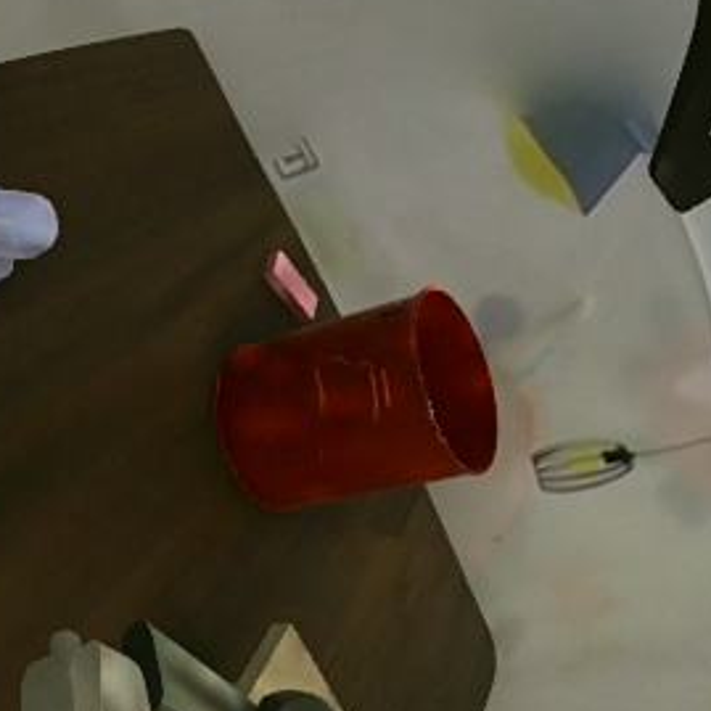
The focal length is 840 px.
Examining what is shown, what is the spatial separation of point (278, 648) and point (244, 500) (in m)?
0.127

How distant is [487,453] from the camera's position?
43.9cm

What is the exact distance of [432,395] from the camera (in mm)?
479

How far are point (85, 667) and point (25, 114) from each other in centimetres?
35.2

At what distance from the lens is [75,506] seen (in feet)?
1.112

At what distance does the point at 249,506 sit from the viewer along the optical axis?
444 millimetres

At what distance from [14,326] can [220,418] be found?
0.434 feet

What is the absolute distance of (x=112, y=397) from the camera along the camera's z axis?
0.377 m

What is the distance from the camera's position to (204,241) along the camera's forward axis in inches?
18.77

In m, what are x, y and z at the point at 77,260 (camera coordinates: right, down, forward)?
(-0.130, -0.047, 0.382)

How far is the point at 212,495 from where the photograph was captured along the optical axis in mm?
420

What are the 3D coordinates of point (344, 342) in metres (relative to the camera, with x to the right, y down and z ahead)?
(-0.005, -0.006, 0.410)

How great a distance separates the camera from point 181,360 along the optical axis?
16.85 inches

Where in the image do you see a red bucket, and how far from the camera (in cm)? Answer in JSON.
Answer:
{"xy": [352, 400], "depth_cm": 39.7}
